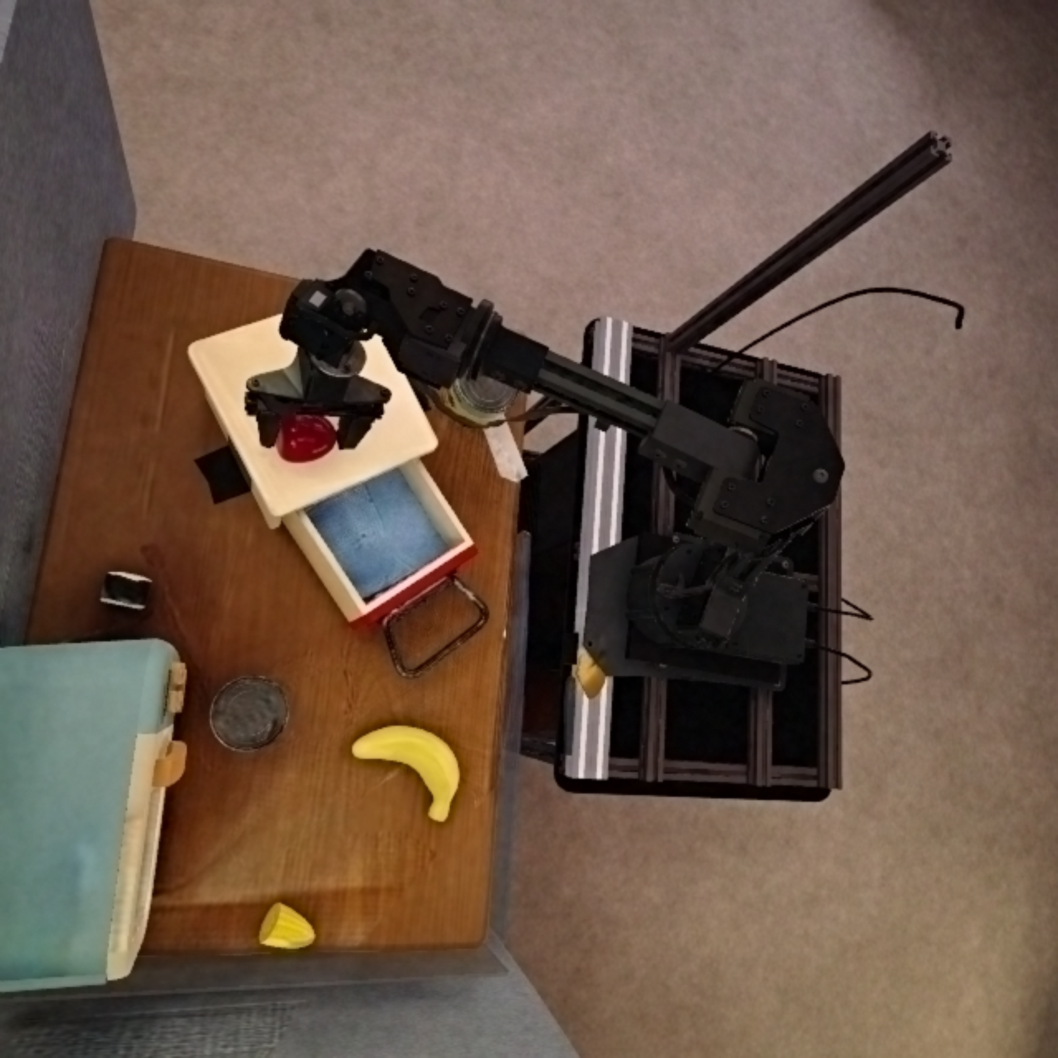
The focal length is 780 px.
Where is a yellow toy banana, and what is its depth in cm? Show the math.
Location: (392, 738)
Endpoints: (377, 730), (454, 793)
Size in pixels = √((454 - 377)² + (793 - 730)²) = 99 px
Physical size ≈ 8.8 cm
Depth = focal length · physical size / size in pixels = 780 · 8.8 / 99 = 69.3 cm
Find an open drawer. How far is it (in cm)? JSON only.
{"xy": [324, 564], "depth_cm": 64.3}
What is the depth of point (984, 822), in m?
1.76
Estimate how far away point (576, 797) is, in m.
1.44
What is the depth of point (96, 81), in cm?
59.9
